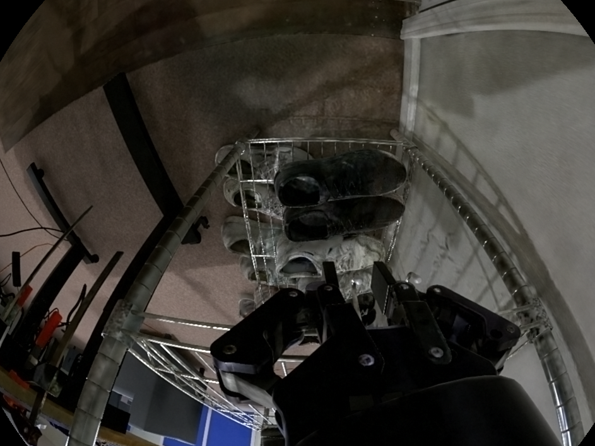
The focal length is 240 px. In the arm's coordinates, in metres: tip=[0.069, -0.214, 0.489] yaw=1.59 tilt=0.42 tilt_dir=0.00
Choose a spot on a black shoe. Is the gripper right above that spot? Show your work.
Black shoe: pixel (312, 183)
Spot straight below the gripper: (323, 118)
Gap right in the picture: about -0.029 m
Gap up in the picture: about -0.102 m
Picture right, in the arm's axes = (cos(yaw), sin(yaw)) = (cos(1.59), sin(1.59)) = (-0.019, 1.000)
Picture up, in the arm's axes = (-sin(yaw), cos(yaw)) = (-1.000, -0.019)
Move = gap right * picture right + gap up * picture up = -0.029 * (-0.019, 1.000) + (-0.102) * (-1.000, -0.019) = (0.103, -0.027) m
New position = tip + move = (0.069, -0.214) + (0.103, -0.027) = (0.172, -0.241) m
Length of the move = sqrt(0.103^2 + (-0.027)^2) = 0.106 m
Lined up (within 0.02 m)? 0.106 >= 0.02, so no
